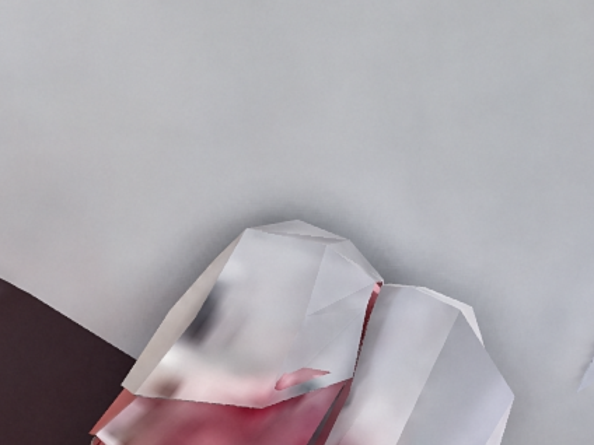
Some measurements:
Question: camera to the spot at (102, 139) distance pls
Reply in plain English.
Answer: 13.1 cm.

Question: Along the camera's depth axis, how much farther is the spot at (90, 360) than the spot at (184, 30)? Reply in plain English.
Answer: Close to 2.3 cm.

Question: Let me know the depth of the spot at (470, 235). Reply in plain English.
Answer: Around 13.4 cm.

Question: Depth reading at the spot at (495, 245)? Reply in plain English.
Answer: Close to 13.4 cm.

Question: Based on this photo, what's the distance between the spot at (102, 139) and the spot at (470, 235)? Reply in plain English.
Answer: That's roughly 4.3 cm.

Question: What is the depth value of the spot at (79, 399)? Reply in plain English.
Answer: Roughly 15.0 cm.

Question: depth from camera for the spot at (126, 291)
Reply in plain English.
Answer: It's 13.9 cm away.

